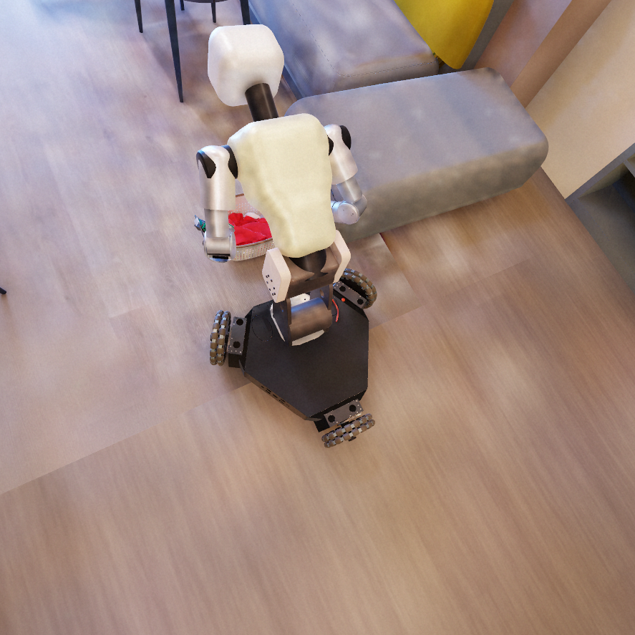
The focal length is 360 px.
Depth of pixel x=109, y=399 from the viewer?
(A) 0.72 meters
(B) 1.27 meters
B

Distance of pixel x=60, y=134 from the lens?
(A) 1.62 meters
(B) 0.93 meters
(C) 4.94 meters
(D) 2.83 meters
A

camera distance: pixel x=26, y=142 less than pixel x=348, y=168?
(A) Yes
(B) No
B

